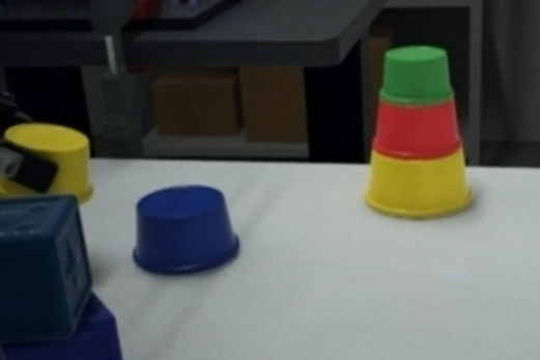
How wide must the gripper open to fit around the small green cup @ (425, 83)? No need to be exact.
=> 5 centimeters.
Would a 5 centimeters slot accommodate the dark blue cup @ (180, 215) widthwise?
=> No.
